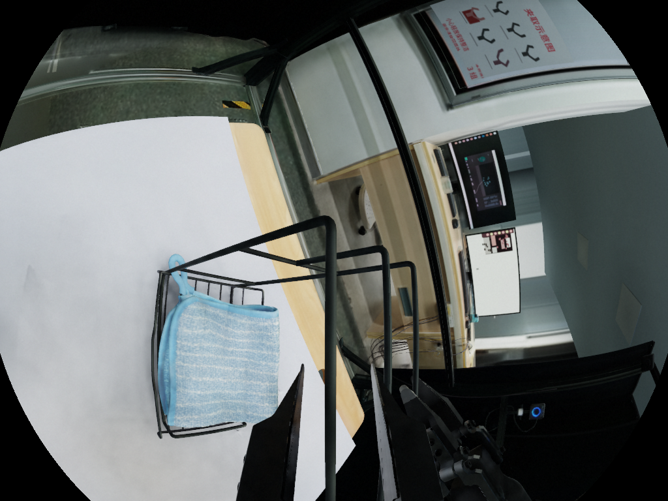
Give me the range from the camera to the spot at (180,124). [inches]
10.8 inches
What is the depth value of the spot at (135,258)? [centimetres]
21.7 centimetres
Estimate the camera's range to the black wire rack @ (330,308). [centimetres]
8.7 centimetres
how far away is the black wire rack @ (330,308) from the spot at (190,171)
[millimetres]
315 millimetres
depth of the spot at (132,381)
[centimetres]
18.1 centimetres
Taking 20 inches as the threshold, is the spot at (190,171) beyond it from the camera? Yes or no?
no
